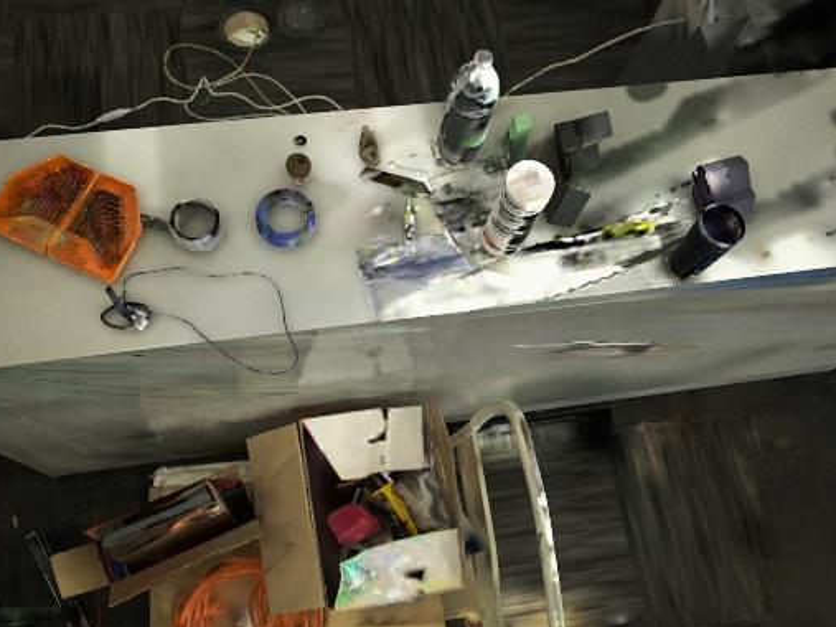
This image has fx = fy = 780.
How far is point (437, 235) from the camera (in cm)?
149.0
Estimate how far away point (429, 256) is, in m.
1.48
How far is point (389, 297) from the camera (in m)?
1.44
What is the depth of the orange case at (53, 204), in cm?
147.8
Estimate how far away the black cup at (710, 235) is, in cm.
147.1
